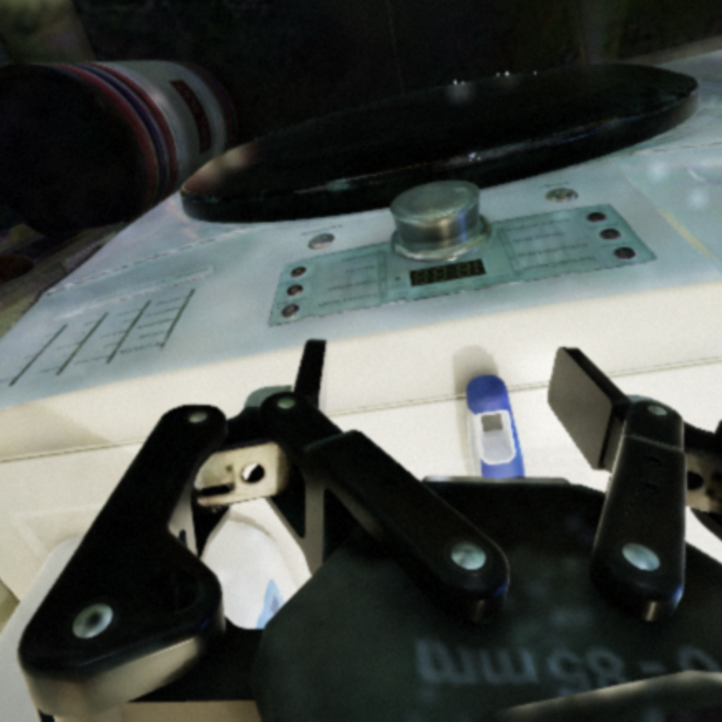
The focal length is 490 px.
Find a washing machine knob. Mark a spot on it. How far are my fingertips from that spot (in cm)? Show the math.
Where the fingertips would meet: at (434, 356), depth ≈ 17.1 cm
Washing machine knob: at (455, 214), depth ≈ 26.4 cm
Forward = object depth − fingertip depth = 26.4 − 17.1 = 9.3 cm
Right of the fingertips ≈ 2.3 cm
Down from the fingertips ≈ -6.9 cm
Distance = √(forward² + right² + down²) = √(9.3² + 2.3² + (-6.9)²) = 11.8 cm
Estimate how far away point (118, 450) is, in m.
0.282
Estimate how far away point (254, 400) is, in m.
0.124
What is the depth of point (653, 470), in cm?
9.1
